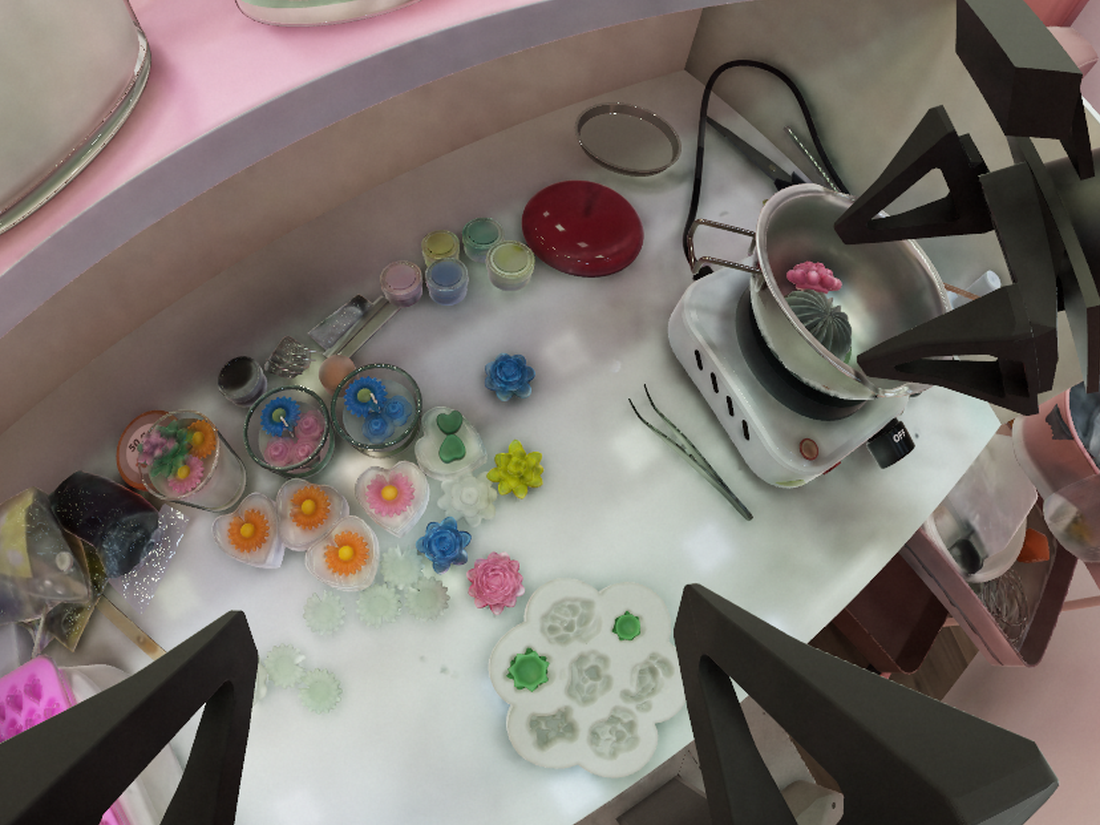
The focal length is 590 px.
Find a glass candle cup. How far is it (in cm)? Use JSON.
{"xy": [384, 399], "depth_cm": 36.1}
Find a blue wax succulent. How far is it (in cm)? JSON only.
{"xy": [451, 545], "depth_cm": 35.9}
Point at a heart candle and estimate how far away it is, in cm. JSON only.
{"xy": [355, 548], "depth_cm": 35.1}
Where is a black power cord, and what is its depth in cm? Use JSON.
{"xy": [811, 124], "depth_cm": 39.8}
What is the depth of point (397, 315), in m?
0.415
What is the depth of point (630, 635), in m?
0.333
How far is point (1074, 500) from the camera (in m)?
0.355
